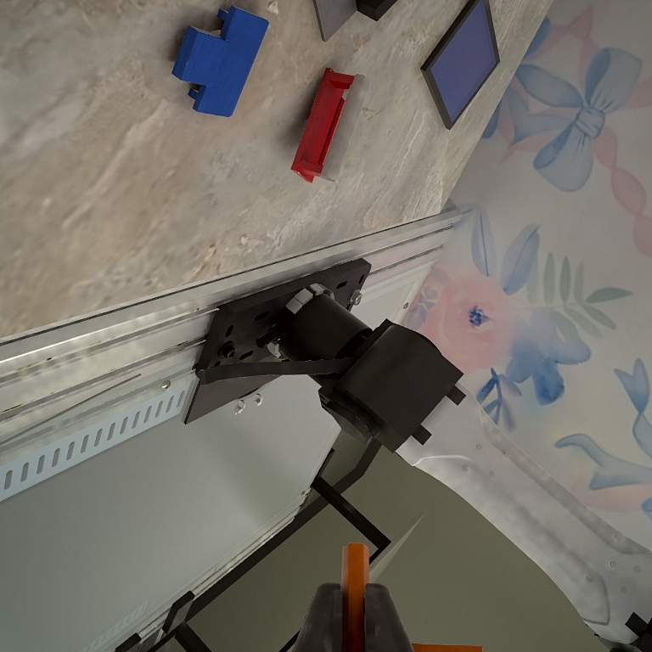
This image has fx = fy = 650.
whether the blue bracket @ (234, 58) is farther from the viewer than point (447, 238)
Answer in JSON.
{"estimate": false}
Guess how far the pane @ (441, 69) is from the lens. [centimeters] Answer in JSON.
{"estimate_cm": 48.8}
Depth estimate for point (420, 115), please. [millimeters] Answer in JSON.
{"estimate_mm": 521}
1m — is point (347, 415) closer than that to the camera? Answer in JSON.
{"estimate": true}
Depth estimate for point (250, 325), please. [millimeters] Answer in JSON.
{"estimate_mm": 491}
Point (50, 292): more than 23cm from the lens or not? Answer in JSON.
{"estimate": true}
